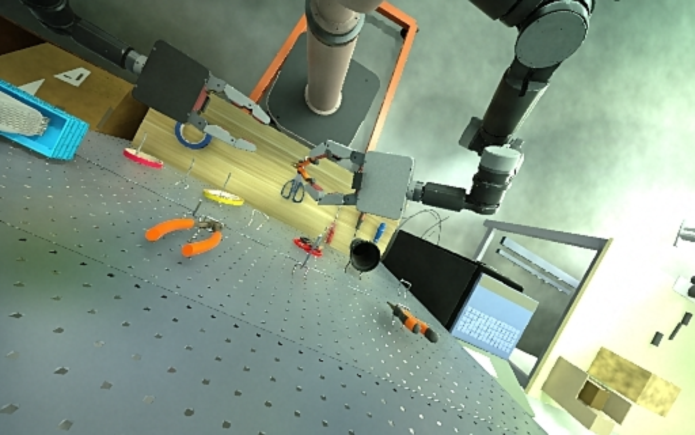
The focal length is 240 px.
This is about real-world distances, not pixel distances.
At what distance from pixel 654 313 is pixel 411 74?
1.751m

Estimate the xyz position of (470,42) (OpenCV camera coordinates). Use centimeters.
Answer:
(82.1, -116.6, 161.9)

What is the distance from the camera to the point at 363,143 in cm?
158.4

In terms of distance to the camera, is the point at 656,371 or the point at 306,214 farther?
the point at 656,371

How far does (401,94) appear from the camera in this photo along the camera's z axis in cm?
158.7

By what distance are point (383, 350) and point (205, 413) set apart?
270 mm

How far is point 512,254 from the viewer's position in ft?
6.060

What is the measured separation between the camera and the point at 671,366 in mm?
1152

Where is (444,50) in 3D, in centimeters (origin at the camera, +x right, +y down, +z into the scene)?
(64.1, -109.8, 159.9)

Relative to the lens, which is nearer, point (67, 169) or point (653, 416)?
point (67, 169)

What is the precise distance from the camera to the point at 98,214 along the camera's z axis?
0.319 m

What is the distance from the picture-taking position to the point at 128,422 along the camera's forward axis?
0.441 feet

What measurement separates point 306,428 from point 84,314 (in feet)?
0.611

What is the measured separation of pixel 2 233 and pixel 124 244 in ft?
0.282

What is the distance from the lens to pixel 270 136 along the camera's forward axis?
0.899 m

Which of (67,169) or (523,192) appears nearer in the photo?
(67,169)

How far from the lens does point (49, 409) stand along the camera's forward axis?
12.3 centimetres
